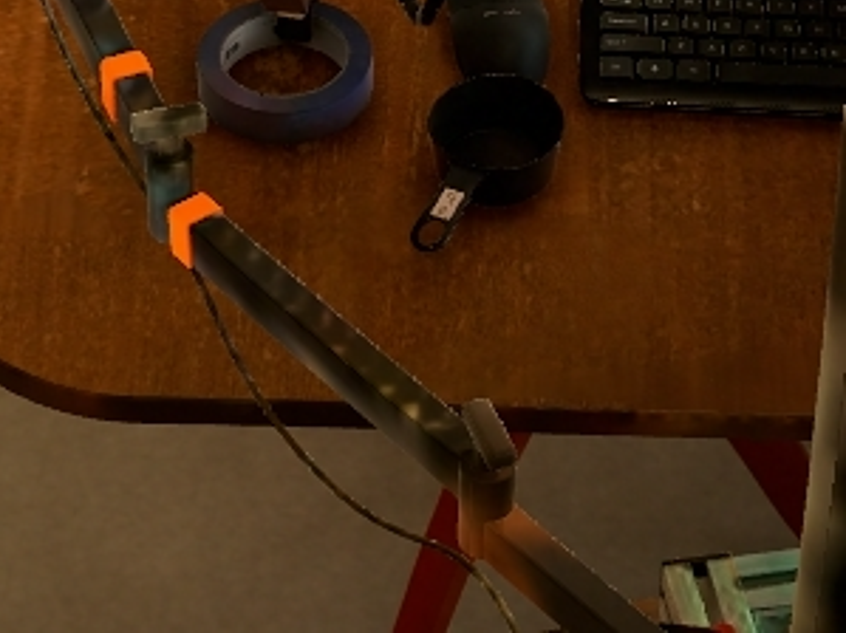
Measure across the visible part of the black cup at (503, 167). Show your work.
True size ≈ 7.4 cm
Edges: (433, 157), (553, 175)
Size in the image = √((553 − 433)² + (175 − 157)²) = 121 px
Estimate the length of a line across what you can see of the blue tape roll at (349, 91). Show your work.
True size ≈ 10.8 cm
Edges: (198, 72), (373, 72)
Size in the image = 373 − 198 = 175 px
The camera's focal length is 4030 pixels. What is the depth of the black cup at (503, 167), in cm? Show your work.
Distance from the camera = focal length × true size / size in the image = 4030 × 7.4 / 121 = 246.5 cm
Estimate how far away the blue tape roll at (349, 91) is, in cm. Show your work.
Distance from the camera = focal length × true size / size in the image = 4030 × 10.8 / 175 = 248.7 cm
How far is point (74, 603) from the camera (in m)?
3.209
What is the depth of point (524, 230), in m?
2.422
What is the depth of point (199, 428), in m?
3.346
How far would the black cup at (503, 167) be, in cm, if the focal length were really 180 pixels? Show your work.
Distance from the camera = focal length × true size / size in the image = 180 × 7.4 / 121 = 11.0 cm
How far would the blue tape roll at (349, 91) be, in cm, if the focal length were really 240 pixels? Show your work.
Distance from the camera = focal length × true size / size in the image = 240 × 10.8 / 175 = 14.8 cm
